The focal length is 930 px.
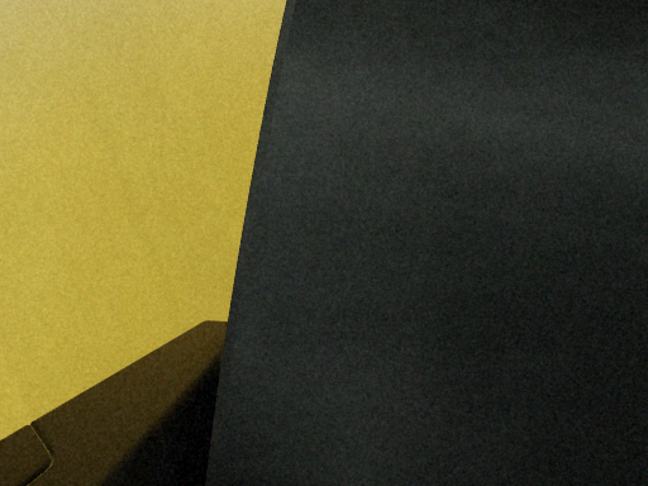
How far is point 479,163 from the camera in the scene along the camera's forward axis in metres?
0.08

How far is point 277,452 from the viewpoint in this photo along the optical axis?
8.2 centimetres

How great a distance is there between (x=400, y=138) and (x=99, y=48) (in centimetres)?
18.4

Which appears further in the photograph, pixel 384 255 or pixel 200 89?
pixel 200 89

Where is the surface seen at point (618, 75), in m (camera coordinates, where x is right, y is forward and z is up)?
(0.027, 0.085, 0.015)

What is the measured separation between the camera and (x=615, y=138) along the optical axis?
3.25 inches

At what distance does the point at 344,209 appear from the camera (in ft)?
0.27

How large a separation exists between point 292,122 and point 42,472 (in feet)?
0.12

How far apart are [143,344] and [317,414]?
166 mm

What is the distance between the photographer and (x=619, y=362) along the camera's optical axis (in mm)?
80

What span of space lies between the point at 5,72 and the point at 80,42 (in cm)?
2.0

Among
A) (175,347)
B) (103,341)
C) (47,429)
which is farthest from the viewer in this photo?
(103,341)

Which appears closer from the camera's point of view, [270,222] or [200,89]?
[270,222]

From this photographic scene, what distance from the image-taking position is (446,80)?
0.08m

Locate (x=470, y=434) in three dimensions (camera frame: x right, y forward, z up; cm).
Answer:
(1.3, 8.1, -1.7)

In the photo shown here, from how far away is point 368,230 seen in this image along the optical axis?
0.08 m

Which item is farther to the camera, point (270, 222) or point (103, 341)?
point (103, 341)

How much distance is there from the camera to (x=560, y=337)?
0.262 feet

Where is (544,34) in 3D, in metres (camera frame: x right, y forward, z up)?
(0.020, 0.086, 0.019)

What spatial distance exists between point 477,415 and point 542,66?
0.105 feet

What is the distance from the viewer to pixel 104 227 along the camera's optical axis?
24.3 centimetres

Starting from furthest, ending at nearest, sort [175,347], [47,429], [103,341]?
[103,341] > [175,347] > [47,429]

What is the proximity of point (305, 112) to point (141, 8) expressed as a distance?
182 millimetres
